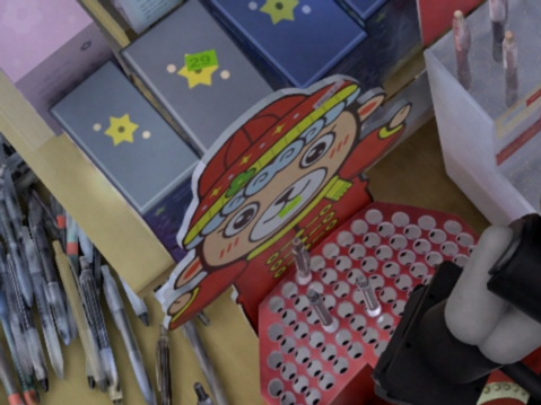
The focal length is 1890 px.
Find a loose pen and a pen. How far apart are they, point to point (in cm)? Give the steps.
Loose pen: pixel (166, 403), depth ≈ 166.1 cm
Pen: pixel (93, 352), depth ≈ 166.5 cm
Gap across the image ≈ 7.9 cm
Depth gap = 166.5 − 166.1 = 0.4 cm
Straight-line distance = √(gap across the image² + depth gap²) = √(7.9² + 0.4²) = 7.9 cm
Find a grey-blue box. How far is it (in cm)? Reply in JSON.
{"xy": [141, 172], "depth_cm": 132.7}
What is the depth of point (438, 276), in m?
1.282
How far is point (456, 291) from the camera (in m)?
1.209
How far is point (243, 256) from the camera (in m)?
1.402
